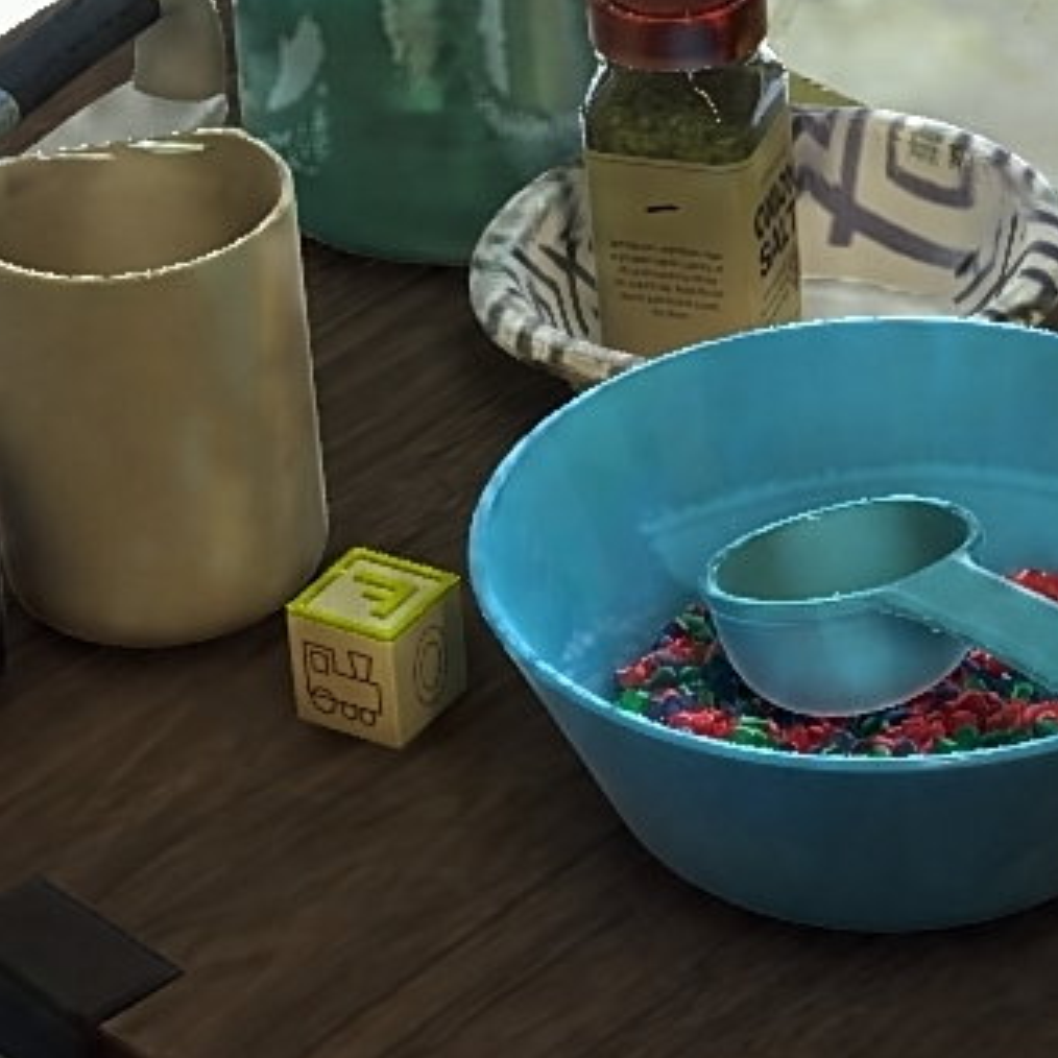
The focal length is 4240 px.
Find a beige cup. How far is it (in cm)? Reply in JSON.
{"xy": [129, 308], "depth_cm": 94.2}
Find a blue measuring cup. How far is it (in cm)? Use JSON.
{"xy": [865, 577], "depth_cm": 94.8}
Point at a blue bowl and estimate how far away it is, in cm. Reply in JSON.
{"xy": [552, 524], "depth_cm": 93.6}
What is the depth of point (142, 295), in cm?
94.1
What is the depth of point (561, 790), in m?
0.941
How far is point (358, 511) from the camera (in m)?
1.044
